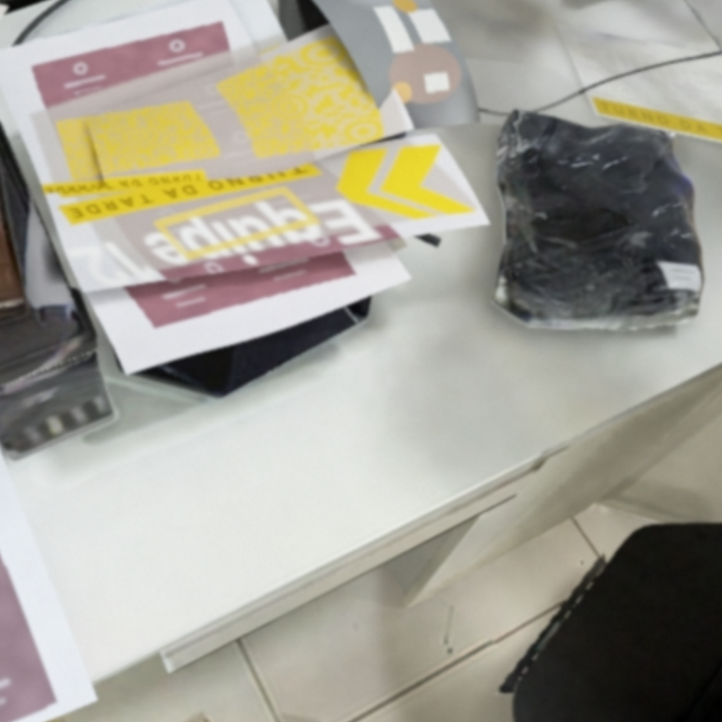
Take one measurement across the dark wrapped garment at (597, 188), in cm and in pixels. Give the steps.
Real size ~ 16.6 cm
Edges: (500, 199), (688, 178)
Apparent size = sqrt((688 - 500)**2 + (199 - 178)**2) = 189 px
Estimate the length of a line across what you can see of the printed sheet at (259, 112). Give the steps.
Real size ~ 21.3 cm
Edges: (101, 165), (364, 78)
Apparent size = sqrt((364 - 101)**2 + (165 - 78)**2) = 277 px
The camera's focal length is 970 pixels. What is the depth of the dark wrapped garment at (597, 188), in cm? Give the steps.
Depth = focal length * real size / apparent size = 970 * 16.6 / 189 = 85.2 cm
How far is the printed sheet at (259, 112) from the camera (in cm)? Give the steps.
Depth = focal length * real size / apparent size = 970 * 21.3 / 277 = 74.6 cm
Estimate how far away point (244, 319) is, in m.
0.66
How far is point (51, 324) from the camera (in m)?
0.66
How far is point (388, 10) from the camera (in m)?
0.77
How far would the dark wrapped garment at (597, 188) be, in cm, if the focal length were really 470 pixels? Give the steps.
Depth = focal length * real size / apparent size = 470 * 16.6 / 189 = 41.3 cm
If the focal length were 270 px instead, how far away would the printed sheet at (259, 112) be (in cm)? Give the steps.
Depth = focal length * real size / apparent size = 270 * 21.3 / 277 = 20.8 cm
